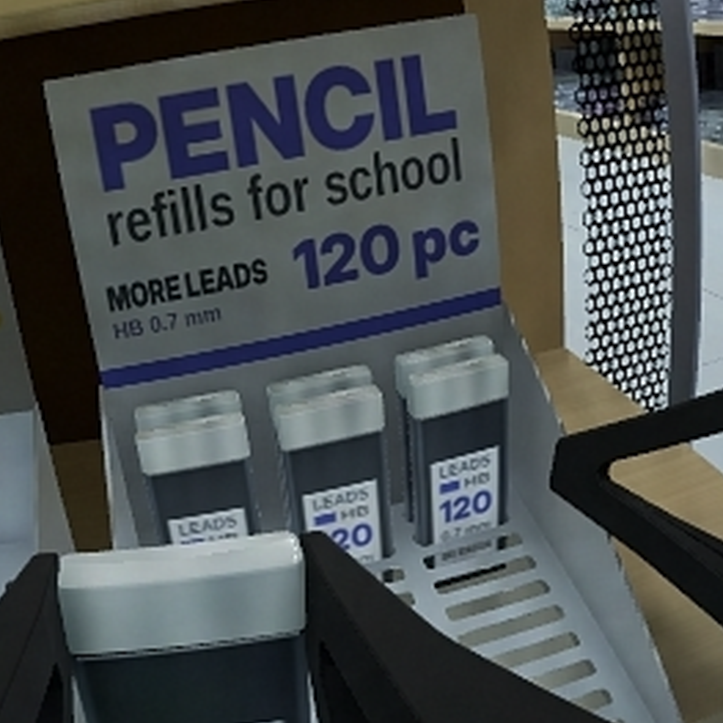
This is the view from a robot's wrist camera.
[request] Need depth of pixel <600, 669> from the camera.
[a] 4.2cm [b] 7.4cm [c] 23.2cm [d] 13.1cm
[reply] c
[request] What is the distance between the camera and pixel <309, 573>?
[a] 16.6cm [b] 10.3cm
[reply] b
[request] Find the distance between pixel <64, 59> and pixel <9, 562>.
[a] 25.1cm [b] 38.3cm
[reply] a
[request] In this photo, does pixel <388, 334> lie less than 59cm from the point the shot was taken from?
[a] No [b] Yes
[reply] b
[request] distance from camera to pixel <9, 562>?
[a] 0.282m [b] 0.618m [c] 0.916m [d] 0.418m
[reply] a
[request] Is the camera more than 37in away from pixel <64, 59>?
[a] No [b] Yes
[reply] a
